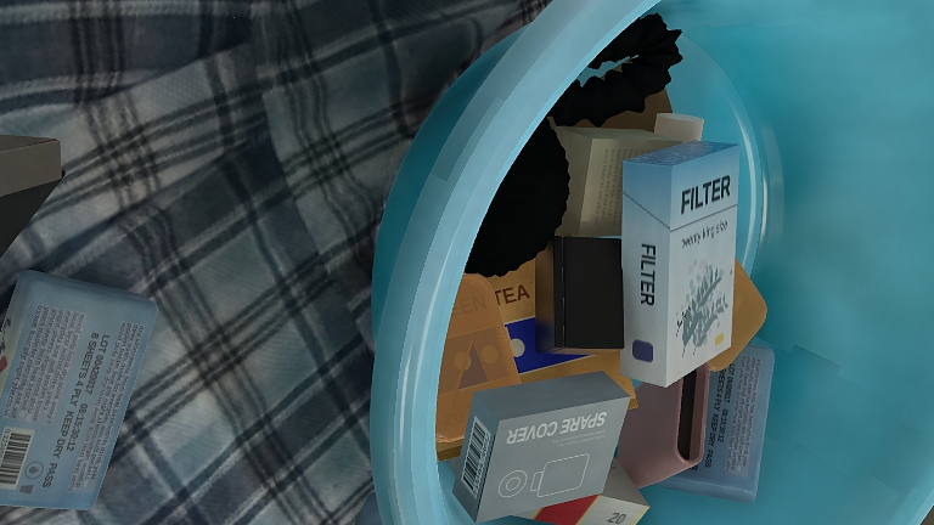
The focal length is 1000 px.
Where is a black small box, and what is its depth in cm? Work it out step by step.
Location: (596, 323)
Edges: (580, 237), (580, 354)
Span in the image = 354 - 237 = 117 px
Physical span ≈ 4.6 cm
Depth = focal length * physical span / span in the image = 1000 * 4.6 / 117 = 39.3 cm
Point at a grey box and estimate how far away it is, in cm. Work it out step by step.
Location: (564, 429)
Edges: (459, 460), (620, 433)
Span in the image = sqrt((620 - 459)^2 + (460 - 433)^2) = 163 px
Physical span ≈ 6.4 cm
Depth = focal length * physical span / span in the image = 1000 * 6.4 / 163 = 39.3 cm
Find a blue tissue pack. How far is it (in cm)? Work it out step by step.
Location: (78, 419)
Edges: (21, 506), (91, 283)
Span in the image = sqrt((91 - 21)^2 + (506 - 283)^2) = 234 px
Physical span ≈ 7.5 cm
Depth = focal length * physical span / span in the image = 1000 * 7.5 / 234 = 32.1 cm
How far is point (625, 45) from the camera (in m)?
0.401
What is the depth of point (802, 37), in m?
0.422
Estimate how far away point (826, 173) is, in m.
0.479
